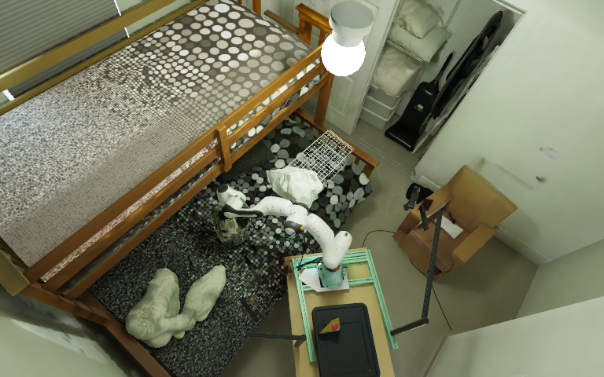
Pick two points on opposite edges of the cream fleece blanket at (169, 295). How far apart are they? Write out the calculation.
True size ~ 41.5 cm
Edges: (149, 282), (205, 318)
Apparent size = sqrt((205 - 149)**2 + (318 - 282)**2) = 67 px
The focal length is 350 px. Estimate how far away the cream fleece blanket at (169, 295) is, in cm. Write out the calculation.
Distance = focal length * true size / apparent size = 350 * 41.5 / 67 = 216.8 cm
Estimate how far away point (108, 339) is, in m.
2.333
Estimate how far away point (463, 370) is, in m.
2.366
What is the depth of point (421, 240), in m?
3.024
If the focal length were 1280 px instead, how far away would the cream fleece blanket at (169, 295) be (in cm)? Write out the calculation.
Distance = focal length * true size / apparent size = 1280 * 41.5 / 67 = 792.8 cm
